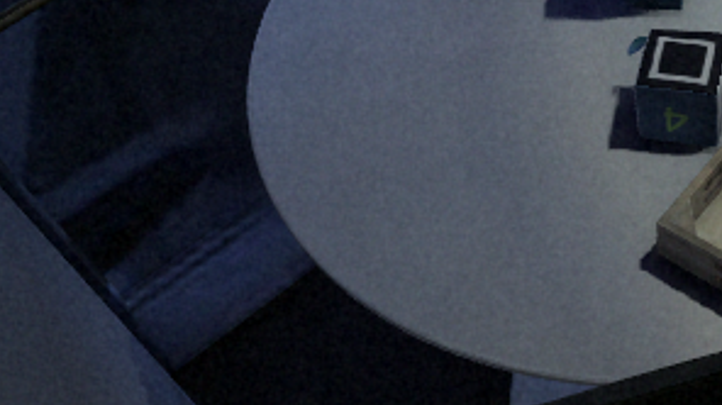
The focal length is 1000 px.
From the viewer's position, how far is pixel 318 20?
4.056ft

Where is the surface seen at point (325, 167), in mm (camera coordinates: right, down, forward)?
(-38, -39, 1095)

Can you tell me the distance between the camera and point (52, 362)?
1097mm

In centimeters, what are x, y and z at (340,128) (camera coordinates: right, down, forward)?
(-2.3, -8.3, 112.3)

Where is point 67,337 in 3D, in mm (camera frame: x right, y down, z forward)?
(-358, 164, 1263)

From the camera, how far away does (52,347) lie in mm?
1140

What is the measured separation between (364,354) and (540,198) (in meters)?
1.244

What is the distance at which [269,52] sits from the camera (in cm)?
122.6

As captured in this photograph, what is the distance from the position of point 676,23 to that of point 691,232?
1.032 ft

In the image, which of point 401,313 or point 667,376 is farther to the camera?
point 401,313

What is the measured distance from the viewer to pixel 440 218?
101.6 cm

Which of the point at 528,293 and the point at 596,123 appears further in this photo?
the point at 596,123

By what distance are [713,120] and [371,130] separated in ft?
1.198

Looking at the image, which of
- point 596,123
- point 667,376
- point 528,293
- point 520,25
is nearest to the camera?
point 667,376

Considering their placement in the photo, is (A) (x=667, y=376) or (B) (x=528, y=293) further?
(B) (x=528, y=293)

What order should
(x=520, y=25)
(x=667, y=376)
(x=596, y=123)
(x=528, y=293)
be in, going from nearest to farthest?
(x=667, y=376) < (x=528, y=293) < (x=596, y=123) < (x=520, y=25)

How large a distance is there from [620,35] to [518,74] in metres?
0.122

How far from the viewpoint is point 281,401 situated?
2176 millimetres

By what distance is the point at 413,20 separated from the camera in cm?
119.3

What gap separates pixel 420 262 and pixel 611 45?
0.333 metres

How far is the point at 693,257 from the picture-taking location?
0.880 m

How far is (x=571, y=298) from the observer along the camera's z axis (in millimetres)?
924

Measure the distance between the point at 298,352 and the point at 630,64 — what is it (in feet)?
4.367
